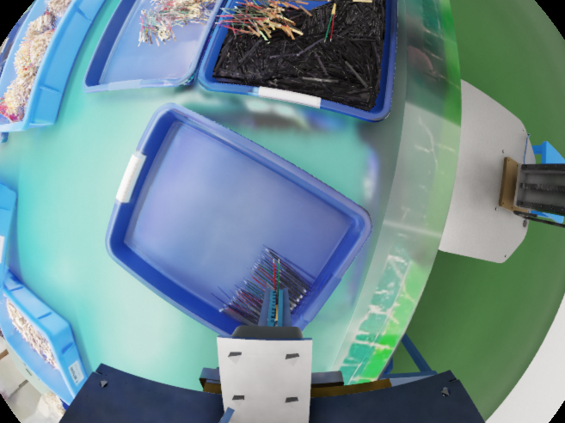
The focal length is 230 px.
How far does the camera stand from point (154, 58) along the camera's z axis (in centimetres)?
18.7

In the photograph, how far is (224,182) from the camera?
199mm

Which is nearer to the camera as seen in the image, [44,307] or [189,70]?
[189,70]

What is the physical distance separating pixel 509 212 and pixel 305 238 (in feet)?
2.655

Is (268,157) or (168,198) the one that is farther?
(168,198)

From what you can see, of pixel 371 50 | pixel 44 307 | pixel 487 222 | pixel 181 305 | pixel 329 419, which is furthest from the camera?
pixel 487 222

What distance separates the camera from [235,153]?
19.6cm

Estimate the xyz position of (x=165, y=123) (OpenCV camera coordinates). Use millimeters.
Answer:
(-110, -84, 186)

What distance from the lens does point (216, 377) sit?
74mm

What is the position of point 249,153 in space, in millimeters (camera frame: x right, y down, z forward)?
(-27, -48, 184)

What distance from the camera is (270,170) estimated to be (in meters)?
0.196

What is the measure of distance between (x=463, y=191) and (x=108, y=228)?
2.523ft

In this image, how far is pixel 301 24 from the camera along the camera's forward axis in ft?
0.519

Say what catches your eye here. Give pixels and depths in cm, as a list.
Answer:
- thin black sleeved wires (291, 274): 20.2 cm
- blue tray (173, 186): 20.1 cm

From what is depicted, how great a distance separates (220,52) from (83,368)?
1.832 ft

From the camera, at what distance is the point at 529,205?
39.5 centimetres

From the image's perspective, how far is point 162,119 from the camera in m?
0.180

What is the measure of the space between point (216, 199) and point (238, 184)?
2.5 centimetres
